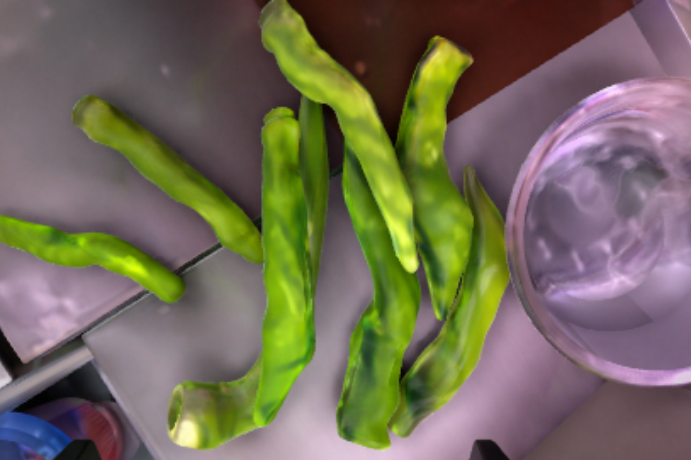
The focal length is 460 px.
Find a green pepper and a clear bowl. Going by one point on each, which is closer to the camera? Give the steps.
Green pepper: pixel (282, 342), depth ≈ 29.3 cm
Clear bowl: pixel (669, 258), depth ≈ 34.6 cm
Compare the depths: 29.3 < 34.6
Closer to the camera: green pepper
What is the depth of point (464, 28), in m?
0.35
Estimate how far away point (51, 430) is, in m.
0.95
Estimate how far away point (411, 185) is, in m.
0.32
